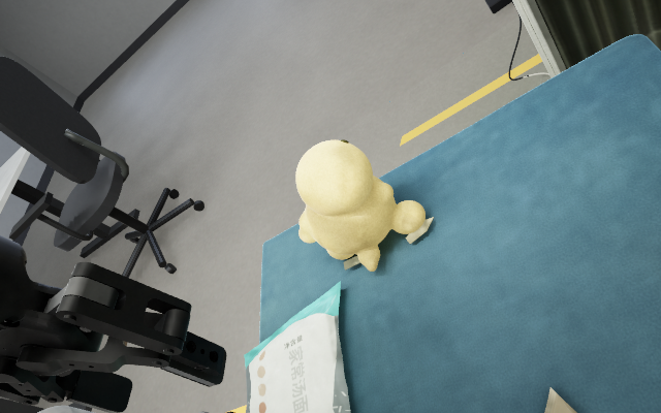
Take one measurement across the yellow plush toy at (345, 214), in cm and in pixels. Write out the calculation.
Actual span ~ 11.3 cm
Edges: (319, 244), (378, 178)
Span in the image = sqrt((378 - 319)**2 + (244 - 178)**2) = 89 px
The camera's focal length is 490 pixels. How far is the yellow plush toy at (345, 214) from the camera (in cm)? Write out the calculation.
Distance from the camera = focal length * actual span / span in the image = 490 * 11.3 / 89 = 62.2 cm
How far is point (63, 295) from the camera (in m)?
0.208
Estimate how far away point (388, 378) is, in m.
0.547
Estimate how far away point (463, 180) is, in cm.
62.4
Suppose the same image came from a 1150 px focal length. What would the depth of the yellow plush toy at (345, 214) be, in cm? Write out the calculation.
Distance from the camera = focal length * actual span / span in the image = 1150 * 11.3 / 89 = 146.0 cm
